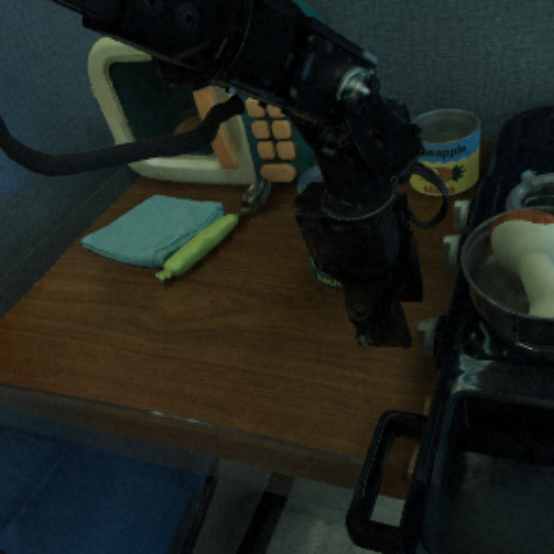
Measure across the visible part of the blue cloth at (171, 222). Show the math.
Physical span: about 11.2 cm
Edge pixels: (111, 259), (207, 201)
Apparent span = sqrt((207 - 111)^2 + (259 - 201)^2) = 112 px
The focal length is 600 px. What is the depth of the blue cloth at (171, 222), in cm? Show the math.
Depth = focal length * physical span / apparent span = 600 * 11.2 / 112 = 60.0 cm
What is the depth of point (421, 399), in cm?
39.7
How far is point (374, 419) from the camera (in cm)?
39.0
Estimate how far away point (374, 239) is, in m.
0.319
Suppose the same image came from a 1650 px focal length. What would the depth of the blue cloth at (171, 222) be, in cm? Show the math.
Depth = focal length * physical span / apparent span = 1650 * 11.2 / 112 = 165.0 cm
